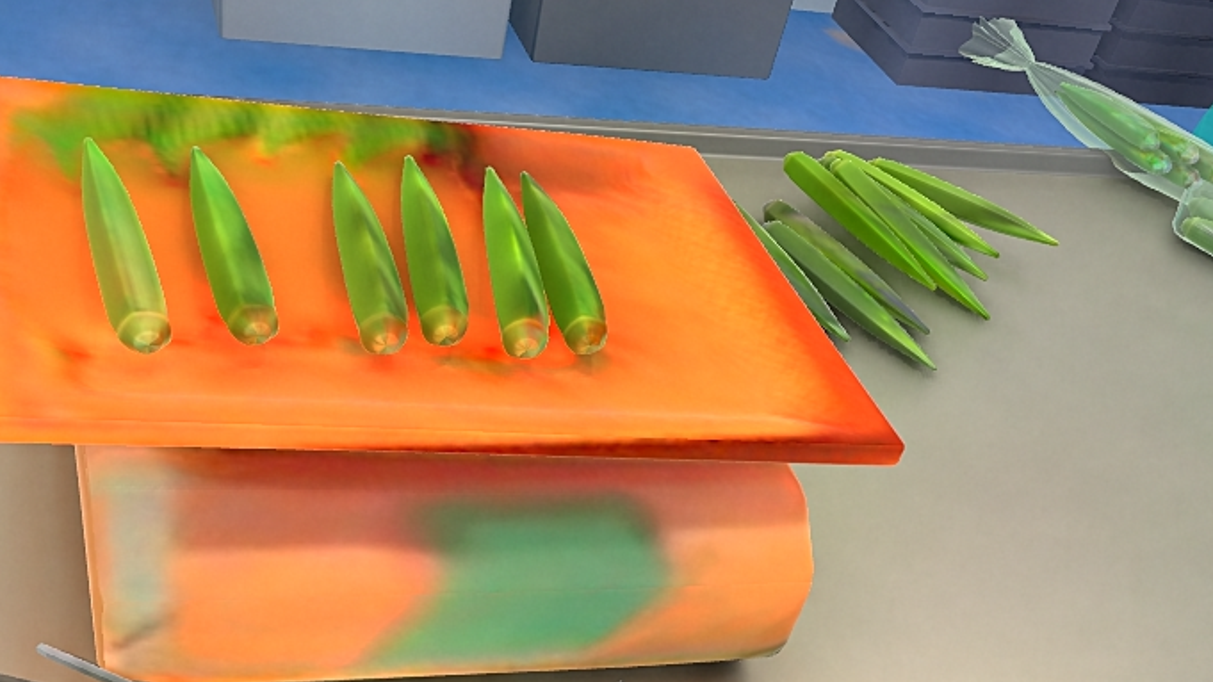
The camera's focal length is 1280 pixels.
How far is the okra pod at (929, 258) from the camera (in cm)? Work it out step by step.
True size ≈ 14.3 cm
Endpoints: (837, 160), (986, 320)
Size in the image = √((986 − 837)² + (320 − 160)²) = 219 px
Depth = focal length × true size / size in the image = 1280 × 14.3 / 219 = 83.6 cm
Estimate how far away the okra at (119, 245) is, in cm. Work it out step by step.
True size ≈ 2.0 cm
Endpoints: (91, 253), (145, 238)
Size in the image = √((145 − 91)² + (253 − 238)²) = 56 px
Depth = focal length × true size / size in the image = 1280 × 2.0 / 56 = 45.7 cm
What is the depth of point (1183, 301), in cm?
88.7
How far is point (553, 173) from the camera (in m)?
0.594
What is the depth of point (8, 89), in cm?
53.1
